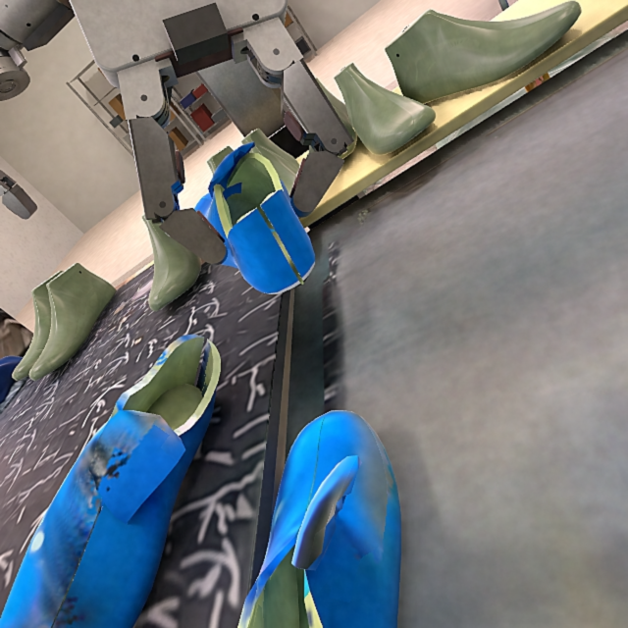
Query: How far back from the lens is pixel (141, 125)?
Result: 0.379 m
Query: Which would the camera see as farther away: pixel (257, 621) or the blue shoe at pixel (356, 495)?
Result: the blue shoe at pixel (356, 495)
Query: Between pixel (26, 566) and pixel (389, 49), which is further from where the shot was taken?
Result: pixel (389, 49)
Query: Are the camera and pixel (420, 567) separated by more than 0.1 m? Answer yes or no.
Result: yes
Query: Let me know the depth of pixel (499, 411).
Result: 0.333 m
